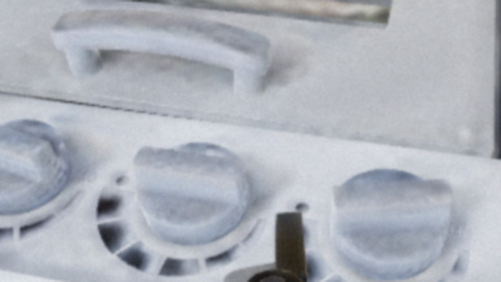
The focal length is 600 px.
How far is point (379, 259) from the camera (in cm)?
18.8
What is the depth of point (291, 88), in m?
0.268
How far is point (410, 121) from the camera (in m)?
0.253
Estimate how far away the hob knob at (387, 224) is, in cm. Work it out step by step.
Actual span: about 3.9 cm
Edges: (330, 224), (449, 224)
Span in pixels = 449 - 330 = 119 px
Depth = focal length * actual span / span in pixels = 600 * 3.9 / 119 = 19.7 cm
